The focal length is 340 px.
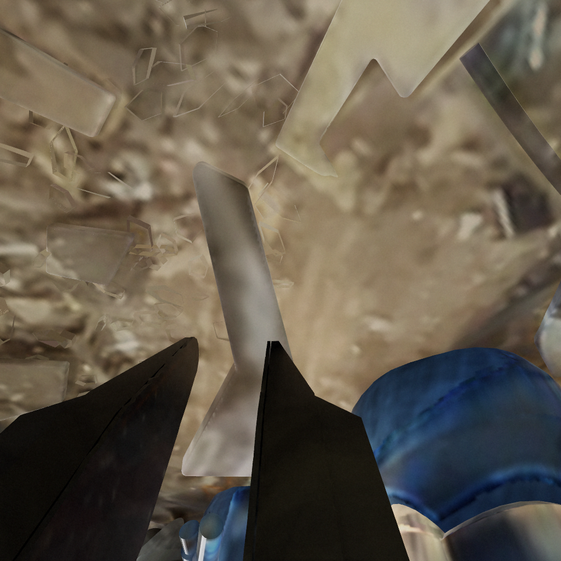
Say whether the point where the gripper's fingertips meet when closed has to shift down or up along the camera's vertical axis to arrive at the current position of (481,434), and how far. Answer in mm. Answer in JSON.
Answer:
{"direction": "down", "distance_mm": 38}

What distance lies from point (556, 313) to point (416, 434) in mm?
70

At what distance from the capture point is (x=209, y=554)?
6.63 inches

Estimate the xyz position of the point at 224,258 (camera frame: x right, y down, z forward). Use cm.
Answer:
(-1.0, -0.4, 5.9)

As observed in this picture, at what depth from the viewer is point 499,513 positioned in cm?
10.3

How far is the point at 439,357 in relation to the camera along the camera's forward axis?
143 millimetres

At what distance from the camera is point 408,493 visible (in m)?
0.123

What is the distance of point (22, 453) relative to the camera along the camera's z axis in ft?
0.109

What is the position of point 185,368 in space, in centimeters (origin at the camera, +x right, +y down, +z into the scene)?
(-1.8, 1.7, 6.4)

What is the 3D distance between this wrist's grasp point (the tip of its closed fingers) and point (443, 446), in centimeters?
9.2

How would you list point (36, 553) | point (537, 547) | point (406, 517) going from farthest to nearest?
point (406, 517) > point (537, 547) > point (36, 553)

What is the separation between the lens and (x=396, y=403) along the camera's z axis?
0.138 metres

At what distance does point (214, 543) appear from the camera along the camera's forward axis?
0.541 ft

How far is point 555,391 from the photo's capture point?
0.427 ft

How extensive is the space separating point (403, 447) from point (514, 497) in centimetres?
3.5

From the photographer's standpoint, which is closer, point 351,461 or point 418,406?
point 351,461

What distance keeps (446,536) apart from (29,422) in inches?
5.12

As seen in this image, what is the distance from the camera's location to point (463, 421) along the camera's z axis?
0.119 meters

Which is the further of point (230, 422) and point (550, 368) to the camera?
point (550, 368)

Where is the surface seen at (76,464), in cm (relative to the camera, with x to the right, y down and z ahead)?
(-1.9, 1.7, 3.2)

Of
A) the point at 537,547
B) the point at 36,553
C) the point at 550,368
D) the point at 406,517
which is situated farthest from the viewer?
the point at 550,368

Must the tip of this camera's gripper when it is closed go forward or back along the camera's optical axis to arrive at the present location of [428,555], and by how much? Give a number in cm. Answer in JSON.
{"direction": "forward", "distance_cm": 3.3}

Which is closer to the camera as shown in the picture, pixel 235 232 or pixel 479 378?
pixel 235 232

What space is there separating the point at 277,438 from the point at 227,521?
20.5cm

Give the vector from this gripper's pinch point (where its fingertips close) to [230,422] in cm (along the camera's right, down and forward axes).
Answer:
(-0.1, 1.7, 0.2)

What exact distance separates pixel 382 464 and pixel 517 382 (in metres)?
0.060
